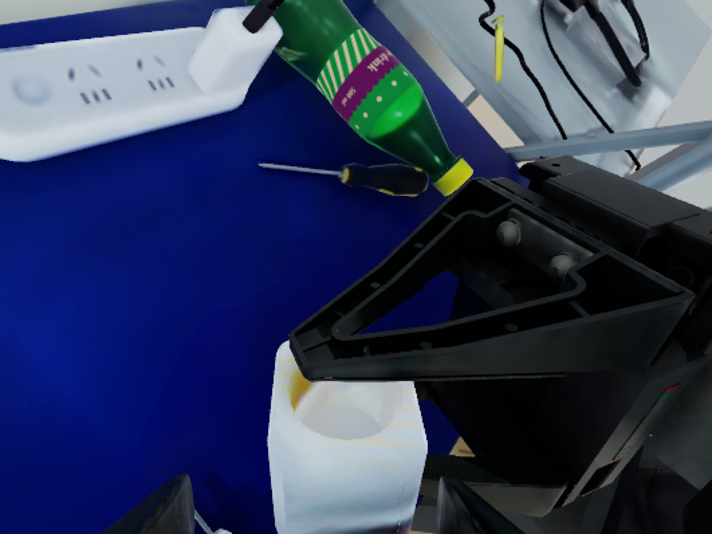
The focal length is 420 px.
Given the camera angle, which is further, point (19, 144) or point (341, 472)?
point (19, 144)

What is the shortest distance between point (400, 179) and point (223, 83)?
15.4 cm

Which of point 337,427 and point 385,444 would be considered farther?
point 337,427

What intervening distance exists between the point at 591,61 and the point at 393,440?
89.7cm

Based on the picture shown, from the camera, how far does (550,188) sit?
12.8cm

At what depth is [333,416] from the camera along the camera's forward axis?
4.64 inches

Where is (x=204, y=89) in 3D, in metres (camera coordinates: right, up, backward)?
(-0.100, 0.115, -0.269)

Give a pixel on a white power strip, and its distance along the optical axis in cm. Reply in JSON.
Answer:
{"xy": [0, 86], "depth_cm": 20.1}

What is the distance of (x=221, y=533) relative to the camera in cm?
17.2

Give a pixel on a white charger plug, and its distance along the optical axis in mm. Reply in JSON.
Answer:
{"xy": [224, 67], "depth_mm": 258}

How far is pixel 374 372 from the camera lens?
0.326ft

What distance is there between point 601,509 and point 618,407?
26.8cm

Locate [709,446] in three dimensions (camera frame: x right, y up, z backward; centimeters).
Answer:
(9.6, -5.0, -12.8)

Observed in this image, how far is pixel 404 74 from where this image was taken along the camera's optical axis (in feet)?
1.144

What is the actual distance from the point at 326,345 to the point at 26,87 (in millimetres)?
230

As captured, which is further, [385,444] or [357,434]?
[357,434]

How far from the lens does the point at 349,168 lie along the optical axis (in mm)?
338

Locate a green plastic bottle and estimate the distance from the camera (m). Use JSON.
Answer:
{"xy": [404, 134], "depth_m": 0.354}

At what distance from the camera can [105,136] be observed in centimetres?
24.0

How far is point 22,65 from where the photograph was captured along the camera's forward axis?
0.698 ft

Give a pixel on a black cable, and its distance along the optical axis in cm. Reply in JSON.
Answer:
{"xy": [252, 23], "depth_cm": 24.6}
